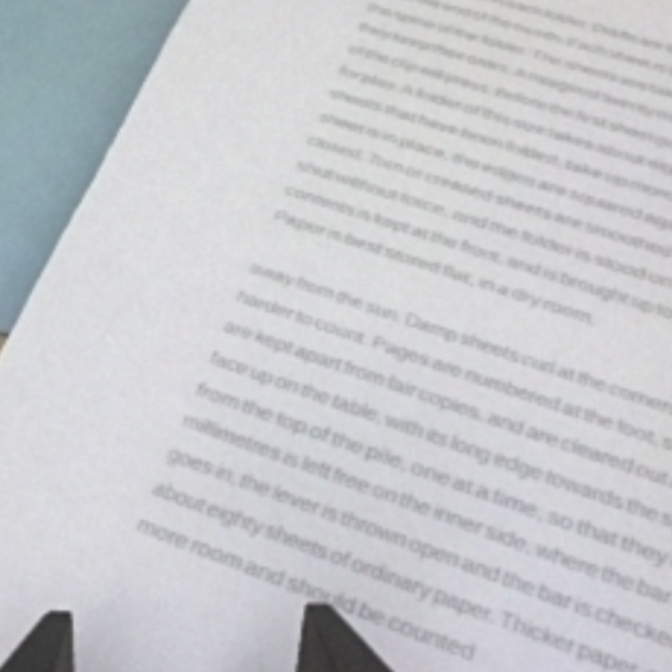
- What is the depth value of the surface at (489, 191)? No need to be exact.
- 19 centimetres
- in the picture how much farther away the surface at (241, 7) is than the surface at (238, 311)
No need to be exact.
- 4 centimetres
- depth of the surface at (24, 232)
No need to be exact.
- 18 centimetres
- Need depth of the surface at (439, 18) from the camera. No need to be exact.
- 21 centimetres
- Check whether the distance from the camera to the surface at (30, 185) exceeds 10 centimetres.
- yes
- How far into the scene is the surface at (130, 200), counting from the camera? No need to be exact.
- 17 centimetres
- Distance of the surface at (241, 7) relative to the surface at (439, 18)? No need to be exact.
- 4 centimetres
